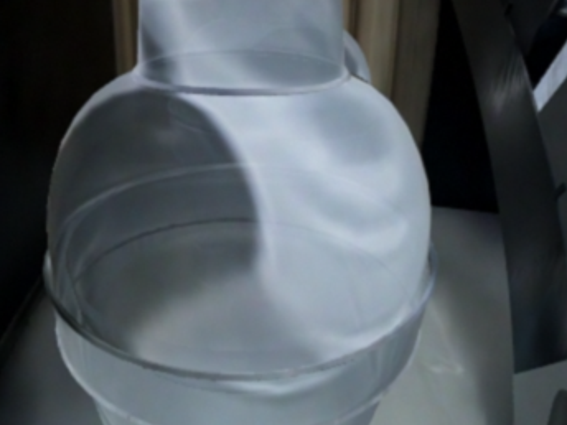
Could you estimate how far the point at column 35, row 178 is from the camera, in centimetres? Round it. Write numbers in words.
Answer: Twenty-nine centimetres
Given 20 centimetres, is the point at column 478, row 58 nearer the camera than that? Return a boolean.
Answer: False
How far into the scene is the point at column 495, row 112, counting from the camera, in centimetres? Round it. Write numbers in words.
Answer: Twenty-seven centimetres
